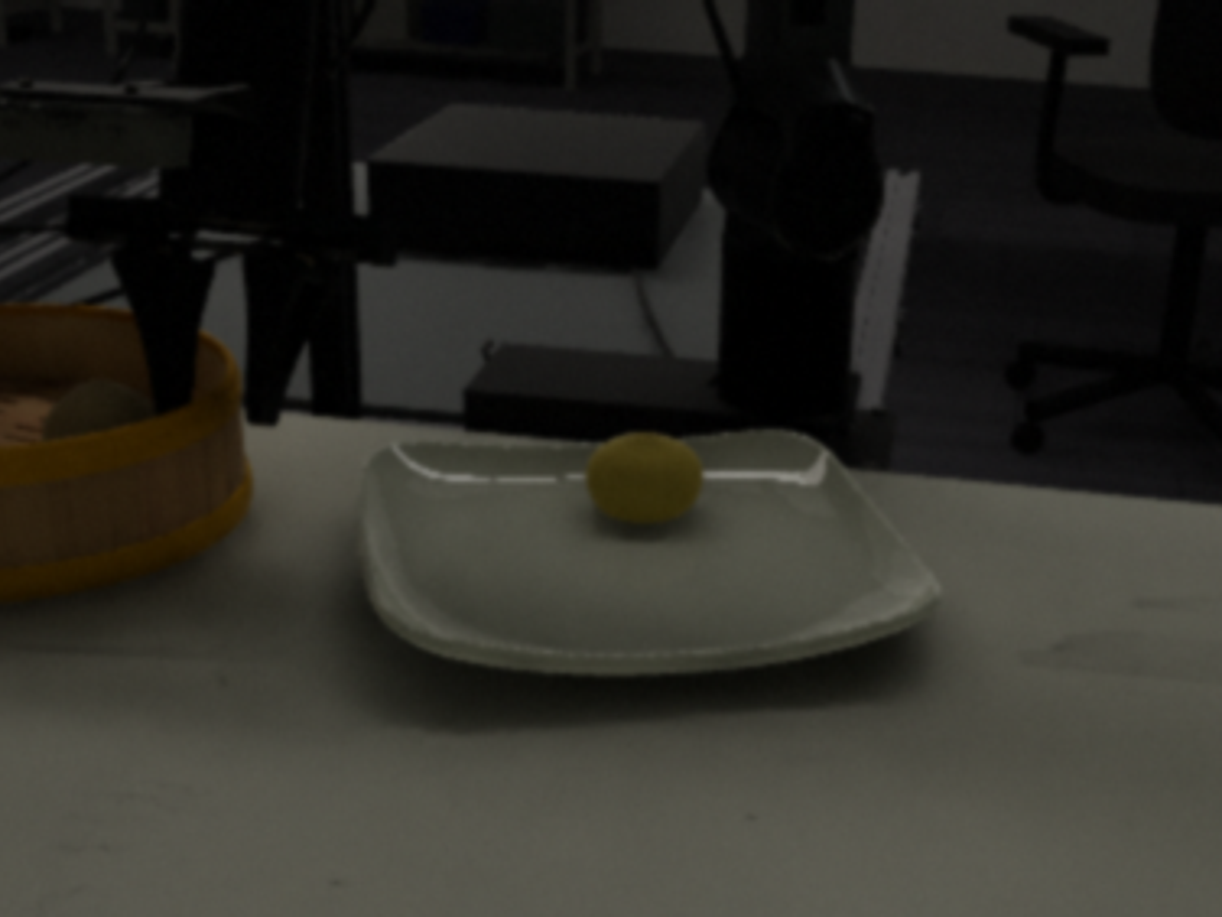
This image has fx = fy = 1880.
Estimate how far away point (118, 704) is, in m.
0.702
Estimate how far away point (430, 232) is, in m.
1.465
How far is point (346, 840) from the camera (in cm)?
62.4
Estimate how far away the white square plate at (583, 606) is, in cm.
81.8
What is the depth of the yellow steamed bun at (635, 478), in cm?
85.9
